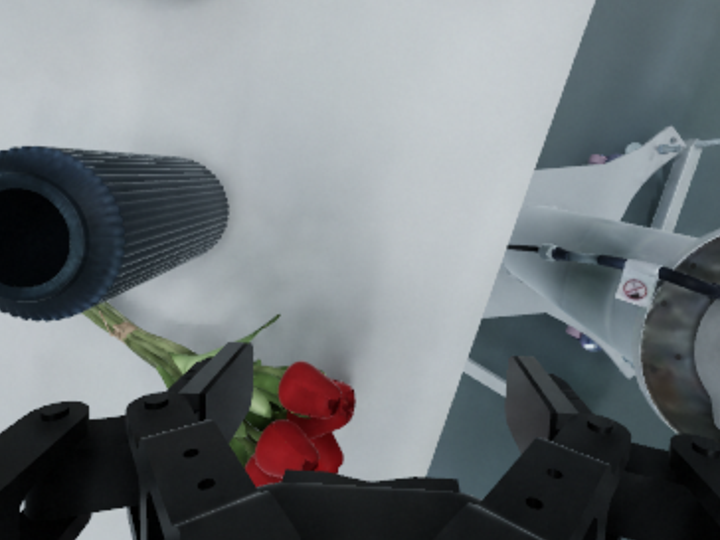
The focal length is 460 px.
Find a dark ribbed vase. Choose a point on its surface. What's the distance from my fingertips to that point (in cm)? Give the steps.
Where the fingertips would meet: at (378, 375), depth ≈ 14.8 cm
Dark ribbed vase: at (131, 206), depth ≈ 25.8 cm
Forward = object depth - fingertip depth = 25.8 - 14.8 = 11.0 cm
Right of the fingertips ≈ -13.8 cm
Down from the fingertips ≈ -5.7 cm
Total distance = √(forward² + right² + down²) = √(11.0² + (-13.8)² + (-5.7)²) = 18.5 cm
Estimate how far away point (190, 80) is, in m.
0.416
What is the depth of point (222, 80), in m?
0.416
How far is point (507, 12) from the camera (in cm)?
41.2
